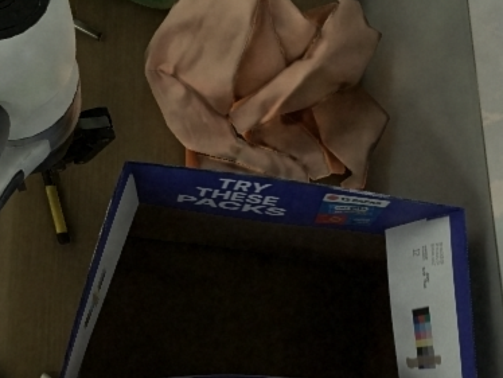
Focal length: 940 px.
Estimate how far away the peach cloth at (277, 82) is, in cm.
86.8
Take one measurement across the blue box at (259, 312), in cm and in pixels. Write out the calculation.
True size ~ 26.1 cm
Endpoints: (85, 286), (474, 346)
Apparent size = sqrt((474 - 85)**2 + (346 - 286)**2) = 394 px
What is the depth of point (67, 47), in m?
0.532
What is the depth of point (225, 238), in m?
0.816
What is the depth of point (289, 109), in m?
0.837
